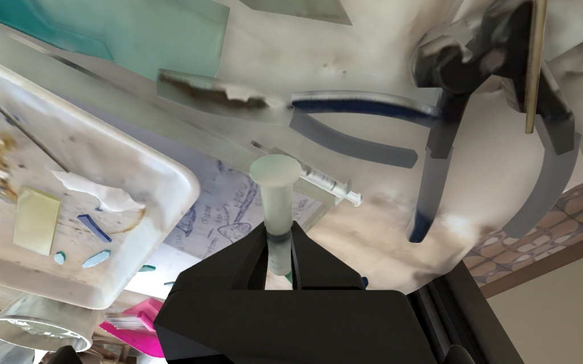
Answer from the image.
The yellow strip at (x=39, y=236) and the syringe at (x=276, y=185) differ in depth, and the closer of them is the syringe.
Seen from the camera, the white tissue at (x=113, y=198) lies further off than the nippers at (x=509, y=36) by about 2.9 inches.
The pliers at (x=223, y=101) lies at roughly 5.6 inches from the camera.
